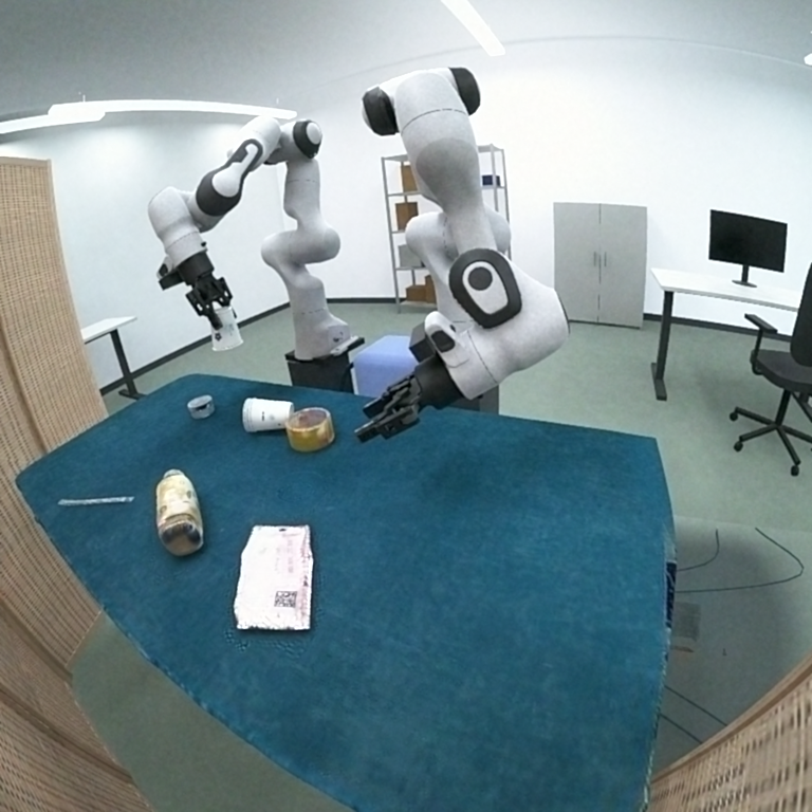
Input: Grasp planning: width of the yellow tape roll? Report lengths in cm.
Output: 9
Input: Tell me the distance from the viewpoint to the yellow tape roll. Report lengths in cm.
Output: 76
